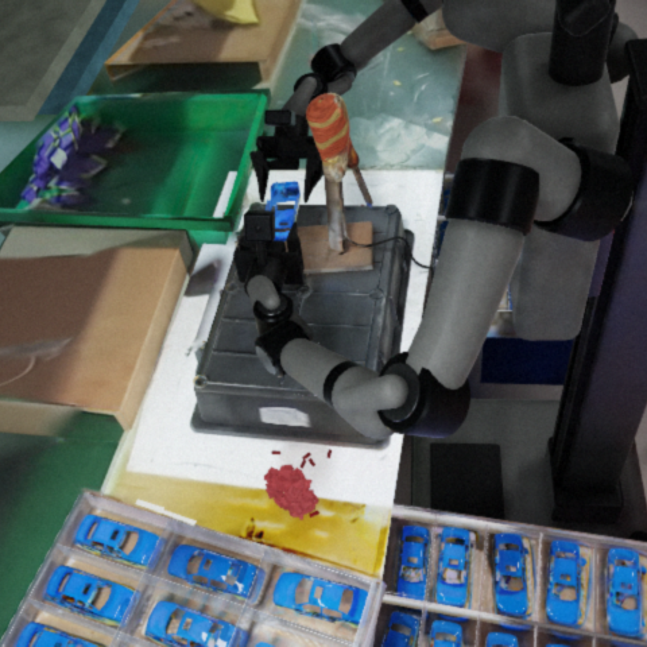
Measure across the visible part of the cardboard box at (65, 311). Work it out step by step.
Actual size ≈ 41.7 cm
Edges: (18, 433), (99, 225)
Apparent size = √((99 - 18)² + (433 - 225)²) = 223 px
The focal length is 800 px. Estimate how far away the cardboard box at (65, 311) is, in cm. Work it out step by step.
Distance = focal length · actual size / apparent size = 800 · 41.7 / 223 = 149.6 cm
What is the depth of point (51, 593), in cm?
111.2
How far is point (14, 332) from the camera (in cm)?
139.1
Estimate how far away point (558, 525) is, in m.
1.639
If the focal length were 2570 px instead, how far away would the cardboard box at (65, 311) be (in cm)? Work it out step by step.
Distance = focal length · actual size / apparent size = 2570 · 41.7 / 223 = 480.6 cm
